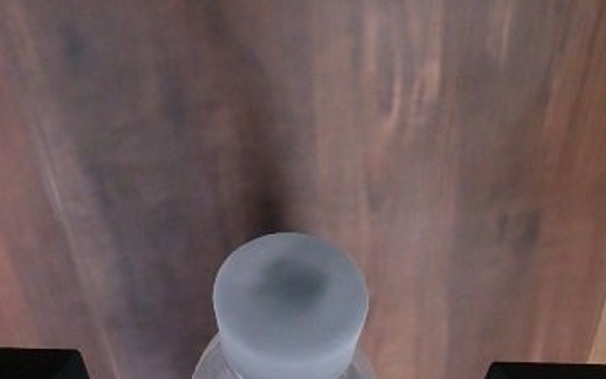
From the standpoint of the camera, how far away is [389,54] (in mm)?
140

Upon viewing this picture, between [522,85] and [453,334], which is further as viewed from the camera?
[453,334]

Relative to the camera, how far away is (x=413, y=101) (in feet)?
0.483

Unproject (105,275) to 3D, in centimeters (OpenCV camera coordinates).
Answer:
(-8.9, 3.8, 15.0)

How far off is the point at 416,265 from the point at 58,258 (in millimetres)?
164

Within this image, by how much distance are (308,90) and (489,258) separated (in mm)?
123

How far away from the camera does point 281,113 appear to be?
140 millimetres

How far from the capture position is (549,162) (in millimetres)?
165

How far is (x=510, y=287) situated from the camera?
7.29 inches

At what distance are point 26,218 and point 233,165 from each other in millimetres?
87

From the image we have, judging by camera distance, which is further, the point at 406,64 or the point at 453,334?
the point at 453,334

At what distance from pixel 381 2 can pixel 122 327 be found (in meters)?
0.180

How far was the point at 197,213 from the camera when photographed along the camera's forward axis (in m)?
0.148

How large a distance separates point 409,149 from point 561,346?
0.156 m

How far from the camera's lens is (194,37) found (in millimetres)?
127

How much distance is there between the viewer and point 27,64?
0.399ft

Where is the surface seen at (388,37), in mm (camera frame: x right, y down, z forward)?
(32, -59, 138)

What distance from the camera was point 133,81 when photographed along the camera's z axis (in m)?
0.129

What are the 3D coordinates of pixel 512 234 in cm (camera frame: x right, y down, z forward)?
(10.2, 2.2, 17.5)
